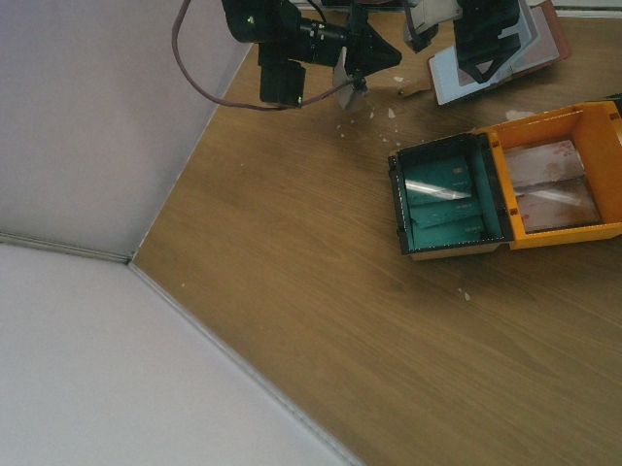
please estimate depth for the white credit card at (566, 160)
A) 24 inches
B) 39 inches
C) 15 inches
D) 65 inches
C)
Say how far the point at (419, 356) is from the black bin at (485, 188).
A) 6 inches
B) 9 inches
B)
What distance separates the black bin at (485, 188) from the camera?
A) 21 inches
B) 14 inches
B)
distance the point at (206, 359) and the green credit card at (441, 175)
A) 19 inches
B) 87 inches
C) 40 inches
D) 189 inches
A)
Which is farther out, the yellow bin at (603, 183) or the point at (143, 25)?
A) the yellow bin at (603, 183)
B) the point at (143, 25)
B)
